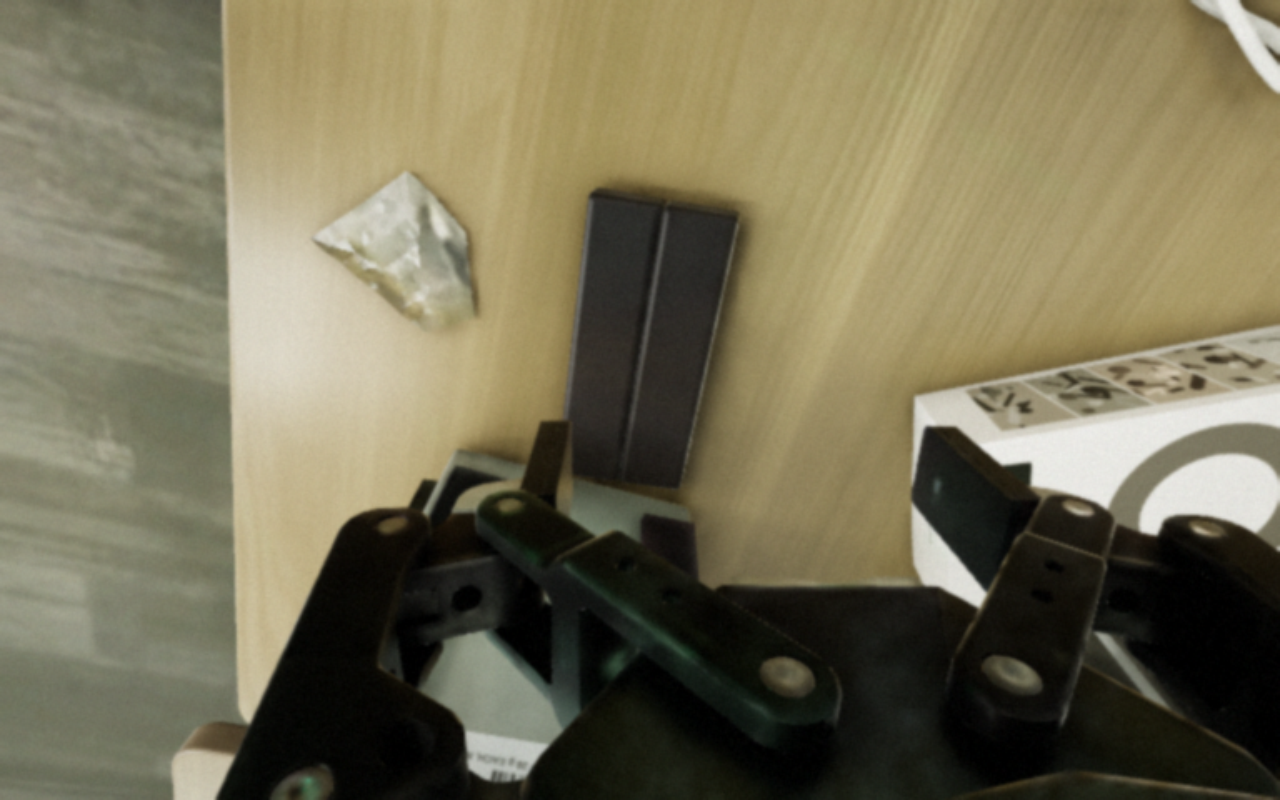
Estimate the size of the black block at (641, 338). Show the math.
True size ≈ 14.4 cm
Edges: (618, 479), (665, 198)
Size in pixels = √((665 - 618)² + (479 - 198)²) = 285 px
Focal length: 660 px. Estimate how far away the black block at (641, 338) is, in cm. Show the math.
Distance from the camera = focal length × true size / size in pixels = 660 × 14.4 / 285 = 33.3 cm
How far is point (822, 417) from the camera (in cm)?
34.7
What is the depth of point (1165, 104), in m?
0.279
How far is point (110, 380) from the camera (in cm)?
103.8
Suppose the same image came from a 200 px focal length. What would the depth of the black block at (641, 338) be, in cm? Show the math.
Distance from the camera = focal length × true size / size in pixels = 200 × 14.4 / 285 = 10.1 cm
